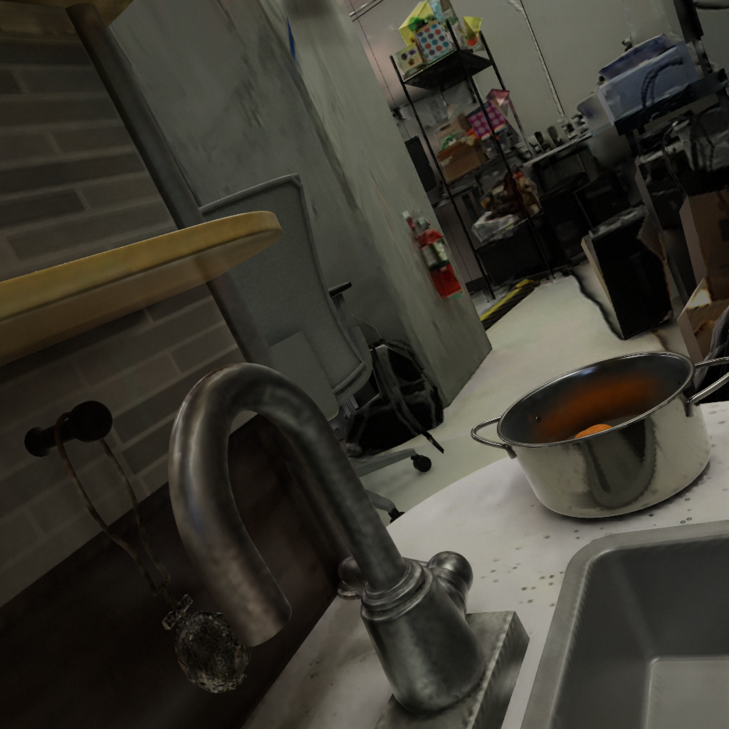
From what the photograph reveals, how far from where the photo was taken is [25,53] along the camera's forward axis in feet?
1.119

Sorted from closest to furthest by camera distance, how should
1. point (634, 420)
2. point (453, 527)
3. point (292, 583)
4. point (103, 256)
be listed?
point (103, 256) < point (634, 420) < point (292, 583) < point (453, 527)

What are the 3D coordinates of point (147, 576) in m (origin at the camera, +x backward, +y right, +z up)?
(-0.282, -0.097, -0.094)

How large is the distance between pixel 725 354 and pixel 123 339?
3.343 feet

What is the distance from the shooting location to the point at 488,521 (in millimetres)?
456

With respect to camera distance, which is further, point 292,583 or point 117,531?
point 292,583

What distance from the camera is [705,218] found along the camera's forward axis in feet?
5.076

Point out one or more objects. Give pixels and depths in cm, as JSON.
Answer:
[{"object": "hanging utensil", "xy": [195, 639], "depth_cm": 29.8}, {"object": "silver pot", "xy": [668, 425], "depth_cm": 36.7}, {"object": "tap spout", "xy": [219, 562], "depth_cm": 19.3}]

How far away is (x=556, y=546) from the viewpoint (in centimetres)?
39.0

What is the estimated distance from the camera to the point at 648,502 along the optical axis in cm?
37.5

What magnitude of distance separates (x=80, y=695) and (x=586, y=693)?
0.777 feet

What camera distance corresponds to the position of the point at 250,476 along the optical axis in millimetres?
419

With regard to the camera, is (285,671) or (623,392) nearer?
(285,671)

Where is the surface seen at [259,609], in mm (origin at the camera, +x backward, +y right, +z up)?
(-197, -33, -76)

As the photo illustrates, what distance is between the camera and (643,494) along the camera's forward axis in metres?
0.373

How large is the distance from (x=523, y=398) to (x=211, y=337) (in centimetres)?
23.3

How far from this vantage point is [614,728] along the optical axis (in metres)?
0.304

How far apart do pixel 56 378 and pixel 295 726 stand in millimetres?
221
